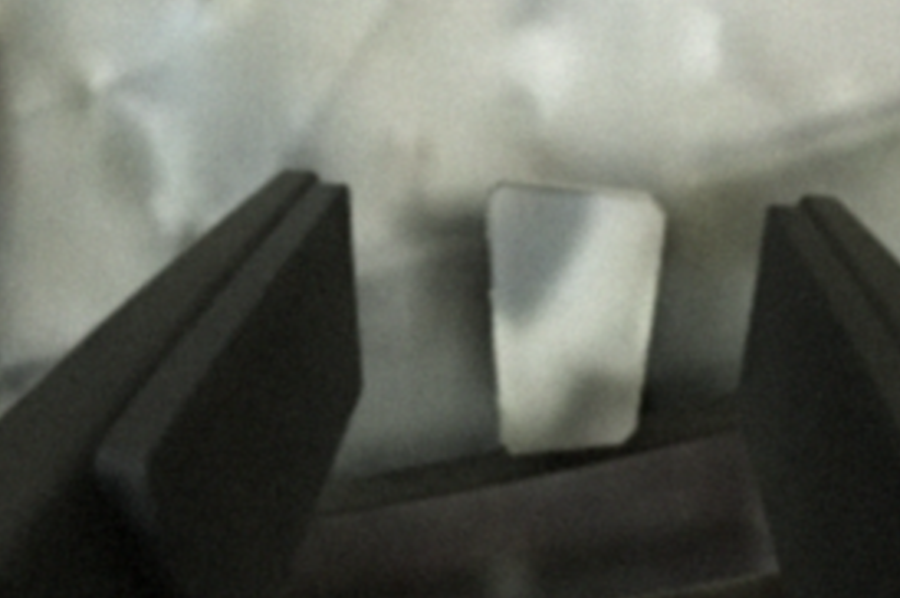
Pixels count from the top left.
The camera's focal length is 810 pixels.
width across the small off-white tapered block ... 1.9 centimetres.
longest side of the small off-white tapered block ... 3.3 centimetres.
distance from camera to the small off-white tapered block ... 9.8 centimetres.
